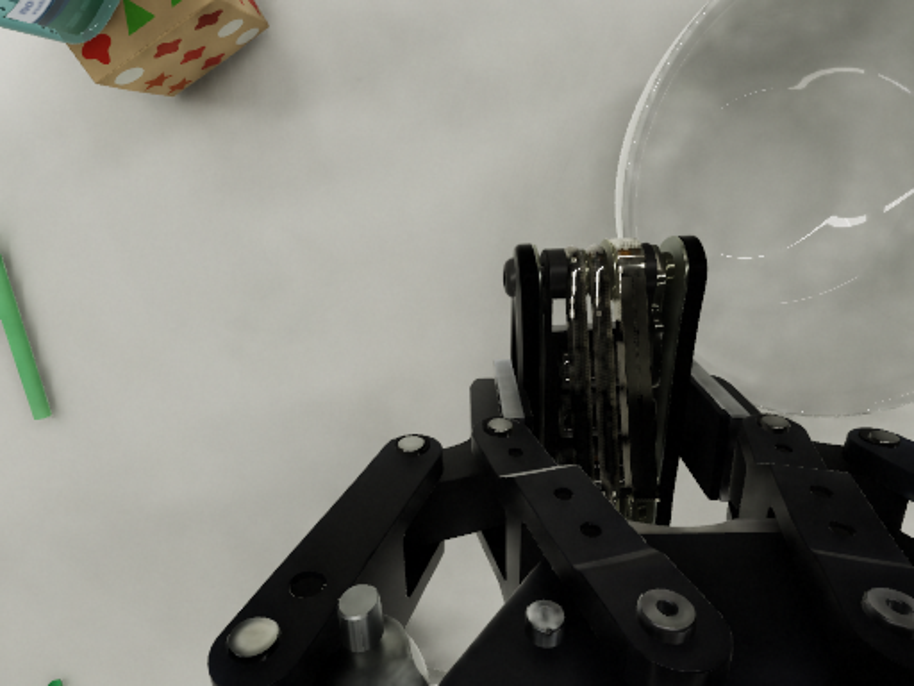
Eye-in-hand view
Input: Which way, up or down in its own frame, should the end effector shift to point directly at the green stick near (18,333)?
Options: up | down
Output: down
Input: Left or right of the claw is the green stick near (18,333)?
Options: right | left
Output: left
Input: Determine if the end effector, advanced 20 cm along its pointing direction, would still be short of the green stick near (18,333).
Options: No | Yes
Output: No
